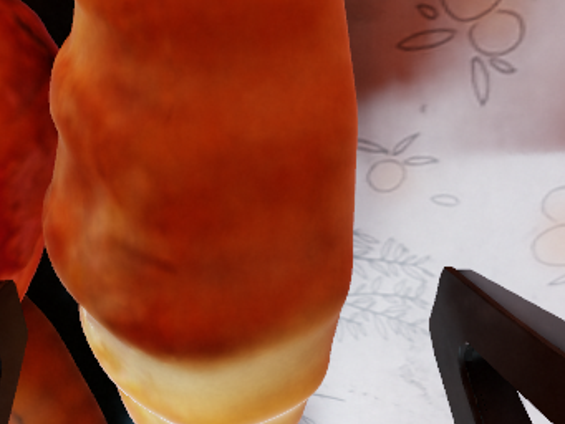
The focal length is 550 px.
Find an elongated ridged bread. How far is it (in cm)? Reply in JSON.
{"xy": [149, 118], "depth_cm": 7.1}
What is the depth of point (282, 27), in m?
0.070
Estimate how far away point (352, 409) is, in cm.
16.1
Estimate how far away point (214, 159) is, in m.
0.068
